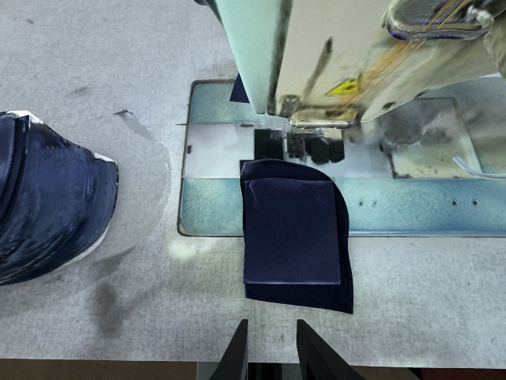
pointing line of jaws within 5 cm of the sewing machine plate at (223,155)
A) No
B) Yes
A) No
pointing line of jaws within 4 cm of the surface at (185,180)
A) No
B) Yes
A) No
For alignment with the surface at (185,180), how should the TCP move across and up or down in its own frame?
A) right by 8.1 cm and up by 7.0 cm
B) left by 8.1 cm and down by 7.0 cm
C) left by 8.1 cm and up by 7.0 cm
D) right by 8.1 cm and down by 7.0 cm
C) left by 8.1 cm and up by 7.0 cm
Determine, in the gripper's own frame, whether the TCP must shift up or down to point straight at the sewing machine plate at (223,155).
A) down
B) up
B) up
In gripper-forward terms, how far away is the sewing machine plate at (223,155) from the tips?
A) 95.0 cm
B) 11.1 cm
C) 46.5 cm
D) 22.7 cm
B) 11.1 cm
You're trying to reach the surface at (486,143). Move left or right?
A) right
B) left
A) right
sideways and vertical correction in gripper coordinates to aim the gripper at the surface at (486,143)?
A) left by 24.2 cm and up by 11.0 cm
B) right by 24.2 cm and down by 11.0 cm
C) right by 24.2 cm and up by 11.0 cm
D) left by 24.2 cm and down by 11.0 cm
C) right by 24.2 cm and up by 11.0 cm
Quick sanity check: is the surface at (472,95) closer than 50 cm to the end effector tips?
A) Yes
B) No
A) Yes
